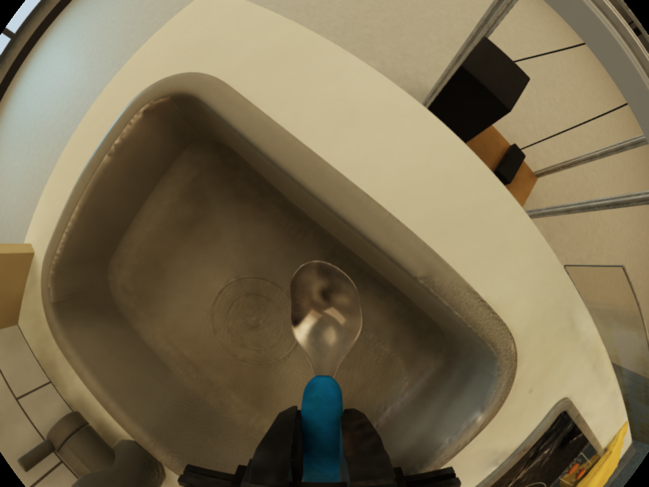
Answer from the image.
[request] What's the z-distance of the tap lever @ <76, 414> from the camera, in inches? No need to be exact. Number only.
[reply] 3
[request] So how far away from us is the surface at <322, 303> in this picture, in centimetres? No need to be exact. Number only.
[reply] 11
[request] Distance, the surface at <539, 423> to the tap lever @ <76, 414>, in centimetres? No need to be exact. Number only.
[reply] 27
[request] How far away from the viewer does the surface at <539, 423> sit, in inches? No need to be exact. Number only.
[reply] 4
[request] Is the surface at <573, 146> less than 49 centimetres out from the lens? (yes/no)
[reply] no
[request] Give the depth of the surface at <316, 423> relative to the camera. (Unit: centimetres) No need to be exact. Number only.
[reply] 10
